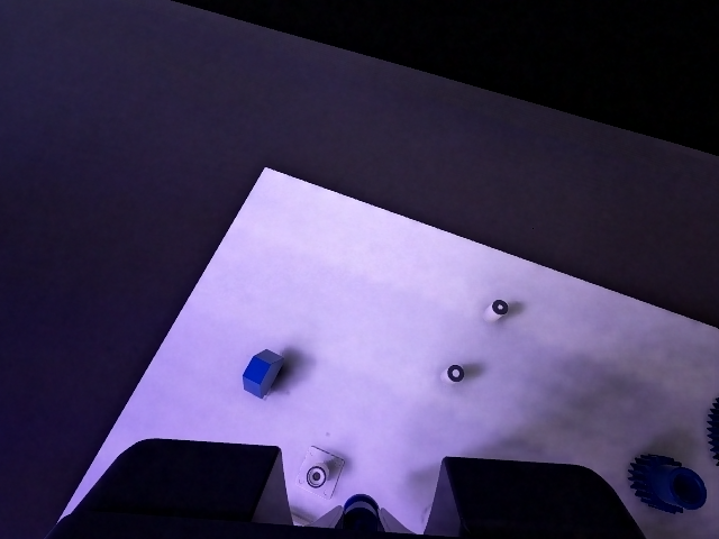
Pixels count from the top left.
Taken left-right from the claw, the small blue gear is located 13.8 cm right.
